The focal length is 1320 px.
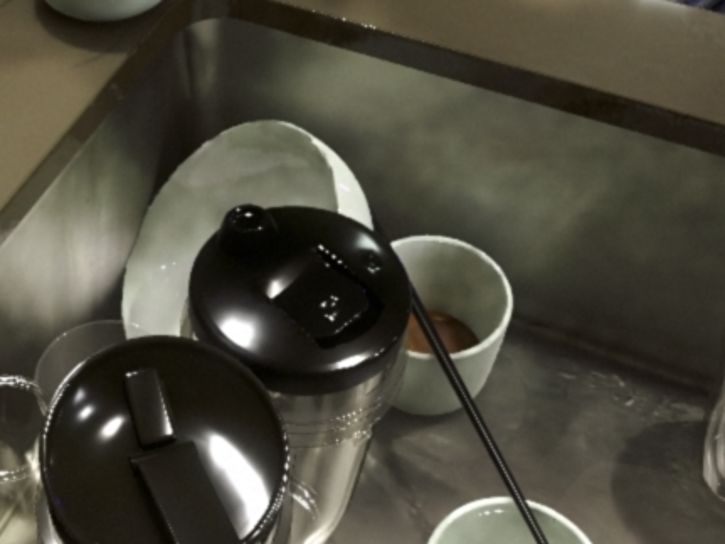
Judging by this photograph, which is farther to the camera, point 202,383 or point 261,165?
point 261,165

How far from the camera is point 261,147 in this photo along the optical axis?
2.544ft

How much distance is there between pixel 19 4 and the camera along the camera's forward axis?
0.712 metres

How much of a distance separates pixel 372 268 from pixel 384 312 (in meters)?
0.024

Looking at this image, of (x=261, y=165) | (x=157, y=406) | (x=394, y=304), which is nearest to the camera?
(x=157, y=406)

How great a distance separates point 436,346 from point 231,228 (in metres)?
0.185

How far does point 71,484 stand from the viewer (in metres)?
0.489

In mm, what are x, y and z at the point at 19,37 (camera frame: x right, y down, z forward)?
(-184, -125, 692)

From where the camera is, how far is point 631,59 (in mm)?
710

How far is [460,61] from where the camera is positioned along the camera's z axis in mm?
710

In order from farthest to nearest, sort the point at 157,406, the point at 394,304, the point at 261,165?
the point at 261,165
the point at 394,304
the point at 157,406

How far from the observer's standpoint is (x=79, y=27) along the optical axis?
27.61 inches

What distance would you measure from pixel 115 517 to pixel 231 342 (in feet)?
0.298

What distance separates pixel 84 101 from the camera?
2.167ft

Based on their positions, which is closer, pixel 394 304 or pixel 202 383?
pixel 202 383

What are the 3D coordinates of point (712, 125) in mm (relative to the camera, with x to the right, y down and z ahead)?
(176, -74, 680)

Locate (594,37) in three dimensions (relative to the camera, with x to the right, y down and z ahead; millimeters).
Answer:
(125, -126, 721)

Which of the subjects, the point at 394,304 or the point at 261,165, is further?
the point at 261,165

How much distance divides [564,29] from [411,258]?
0.157 meters

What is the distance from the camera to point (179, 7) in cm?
72.5

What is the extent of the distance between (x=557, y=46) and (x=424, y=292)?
0.171 metres

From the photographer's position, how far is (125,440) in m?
0.509

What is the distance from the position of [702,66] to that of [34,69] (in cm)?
35.1
